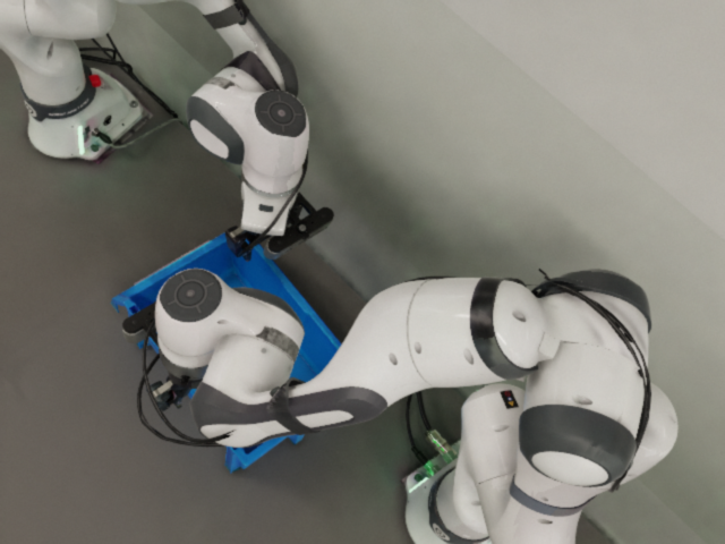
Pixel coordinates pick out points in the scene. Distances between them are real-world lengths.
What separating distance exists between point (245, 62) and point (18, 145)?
0.68 meters

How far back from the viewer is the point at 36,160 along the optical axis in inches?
58.27

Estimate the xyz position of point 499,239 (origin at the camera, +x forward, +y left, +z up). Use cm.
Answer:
(108.3, -19.5, 4.6)

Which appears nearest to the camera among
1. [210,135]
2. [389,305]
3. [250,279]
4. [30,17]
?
[389,305]

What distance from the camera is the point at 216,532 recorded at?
123.8 centimetres

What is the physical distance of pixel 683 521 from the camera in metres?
1.18

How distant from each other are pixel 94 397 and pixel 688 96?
3.392ft

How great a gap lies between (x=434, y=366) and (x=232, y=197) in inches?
35.52

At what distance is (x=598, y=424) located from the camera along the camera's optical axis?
65.8cm

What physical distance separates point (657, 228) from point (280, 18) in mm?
630

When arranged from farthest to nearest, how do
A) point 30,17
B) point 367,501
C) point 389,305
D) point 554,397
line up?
point 367,501 > point 30,17 > point 389,305 > point 554,397

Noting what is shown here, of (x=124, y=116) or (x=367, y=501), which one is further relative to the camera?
(x=124, y=116)

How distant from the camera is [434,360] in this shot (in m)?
0.72

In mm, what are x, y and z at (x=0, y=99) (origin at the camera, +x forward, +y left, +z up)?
(1526, 730, 349)

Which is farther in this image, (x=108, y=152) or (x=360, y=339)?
(x=108, y=152)

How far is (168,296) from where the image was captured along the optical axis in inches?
33.96

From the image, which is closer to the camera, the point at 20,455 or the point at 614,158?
the point at 614,158

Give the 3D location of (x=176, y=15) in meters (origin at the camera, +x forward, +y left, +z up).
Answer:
(1.360, 0.335, 0.461)

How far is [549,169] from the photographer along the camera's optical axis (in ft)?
3.03

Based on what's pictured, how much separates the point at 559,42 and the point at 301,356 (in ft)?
2.57

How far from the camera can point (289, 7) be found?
1.10 meters

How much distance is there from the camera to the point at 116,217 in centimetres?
145.7

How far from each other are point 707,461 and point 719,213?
0.43 meters
